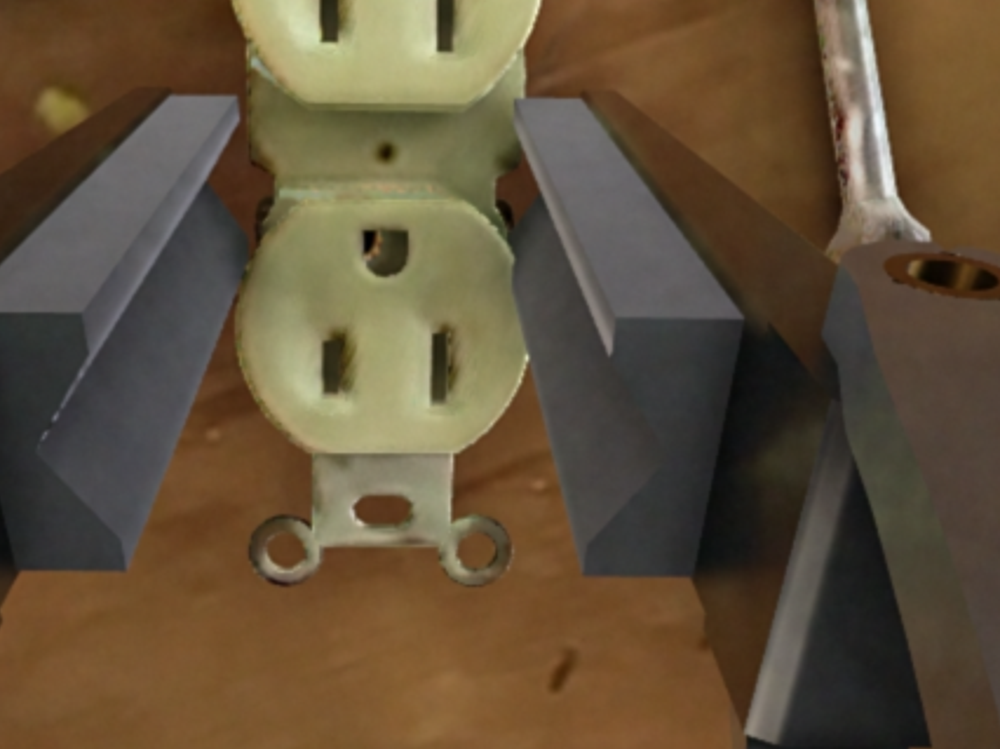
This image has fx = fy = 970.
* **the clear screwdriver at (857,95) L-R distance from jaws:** 63 millimeters to the right.
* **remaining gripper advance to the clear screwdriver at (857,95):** 20 millimeters.
